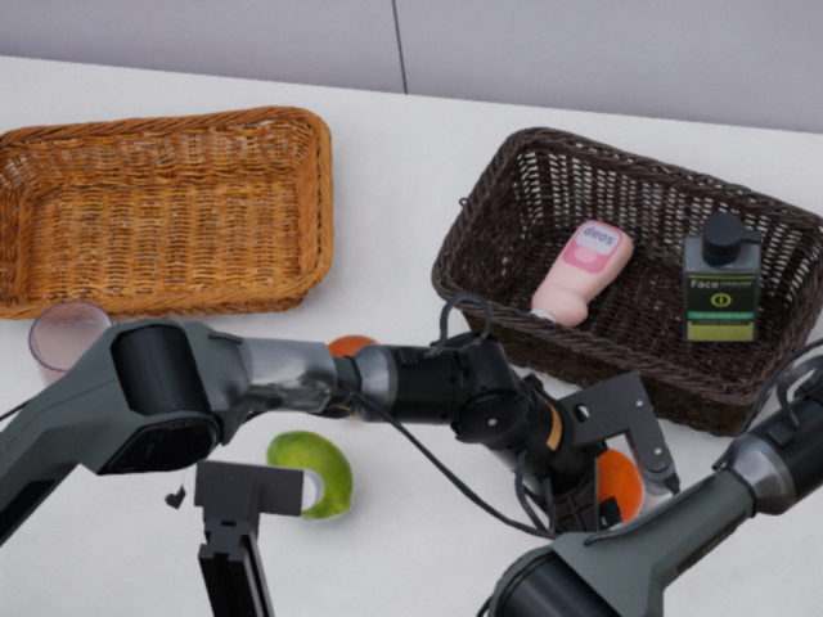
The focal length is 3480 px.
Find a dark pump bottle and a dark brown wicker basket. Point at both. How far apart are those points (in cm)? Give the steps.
Dark pump bottle: pixel (714, 270), depth ≈ 272.8 cm
Dark brown wicker basket: pixel (597, 364), depth ≈ 275.3 cm
Offset in the image plane ≈ 11.7 cm
Depth offset = 275.3 - 272.8 = 2.5 cm
Total distance = √(offset in the image plane² + depth offset²) = √(11.7² + 2.5²) = 12.0 cm
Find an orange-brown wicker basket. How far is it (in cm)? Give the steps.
Location: (40, 193)
Edges: (161, 117), (169, 317)
Span in the image = √((169 - 161)² + (317 - 117)²) = 200 px
Physical span ≈ 17.6 cm
Distance = focal length × physical span / span in the image = 3480 × 17.6 / 200 = 306.2 cm
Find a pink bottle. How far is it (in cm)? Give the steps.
Location: (561, 295)
Edges: (559, 255), (604, 289)
Span in the image = √((604 - 559)² + (289 - 255)²) = 56 px
Physical span ≈ 4.5 cm
Distance = focal length × physical span / span in the image = 3480 × 4.5 / 56 = 279.6 cm
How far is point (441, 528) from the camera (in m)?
2.754
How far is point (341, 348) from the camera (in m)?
2.794
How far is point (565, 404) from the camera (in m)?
2.634
